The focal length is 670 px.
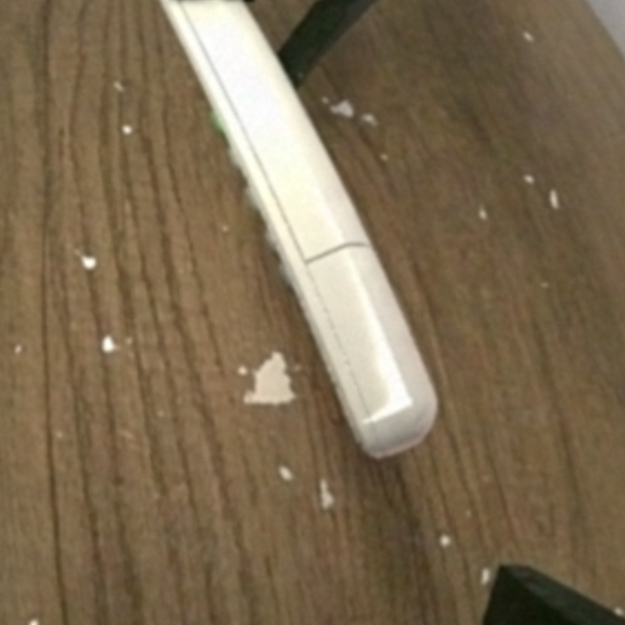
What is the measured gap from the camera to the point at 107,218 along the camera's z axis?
23.9cm

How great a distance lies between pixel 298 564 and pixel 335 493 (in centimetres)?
3.0

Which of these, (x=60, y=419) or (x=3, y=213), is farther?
(x=3, y=213)

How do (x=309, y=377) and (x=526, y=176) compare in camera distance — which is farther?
(x=526, y=176)

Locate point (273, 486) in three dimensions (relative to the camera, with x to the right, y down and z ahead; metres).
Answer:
(-0.012, 0.058, 0.219)

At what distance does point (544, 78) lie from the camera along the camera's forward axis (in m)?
0.46

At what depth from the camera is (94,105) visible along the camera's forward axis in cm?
26.3

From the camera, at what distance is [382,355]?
0.376 feet

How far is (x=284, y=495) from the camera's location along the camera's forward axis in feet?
0.72

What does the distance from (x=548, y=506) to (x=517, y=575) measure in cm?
20.0

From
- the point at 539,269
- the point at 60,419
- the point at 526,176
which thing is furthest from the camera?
the point at 526,176

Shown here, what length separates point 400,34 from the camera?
39.4cm

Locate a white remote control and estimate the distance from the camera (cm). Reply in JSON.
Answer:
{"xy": [253, 125], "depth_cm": 12.8}

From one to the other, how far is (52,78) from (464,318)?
0.682 feet

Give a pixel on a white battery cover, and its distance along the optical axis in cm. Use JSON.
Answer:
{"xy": [360, 284], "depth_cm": 11.8}

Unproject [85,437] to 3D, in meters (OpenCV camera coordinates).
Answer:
(-0.071, 0.039, 0.198)

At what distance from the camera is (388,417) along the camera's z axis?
11.2 centimetres

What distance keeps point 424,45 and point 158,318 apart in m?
0.27

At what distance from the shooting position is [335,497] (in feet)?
0.74
